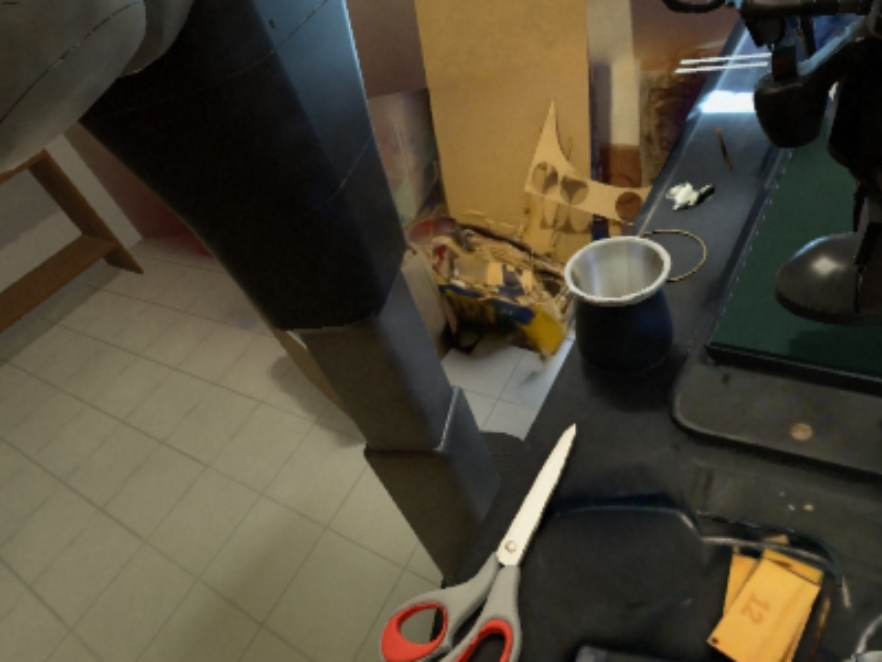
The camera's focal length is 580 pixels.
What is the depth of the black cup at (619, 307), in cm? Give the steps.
Real size: about 11.8 cm
Endpoints: (615, 236), (624, 374)
Size in pixels = sqrt((624 - 615)^2 + (374 - 236)^2) = 138 px
Distance = focal length * real size / size in pixels = 580 * 11.8 / 138 = 49.6 cm
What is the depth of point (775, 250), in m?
0.518
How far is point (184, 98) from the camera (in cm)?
36.6
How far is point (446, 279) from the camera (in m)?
1.692
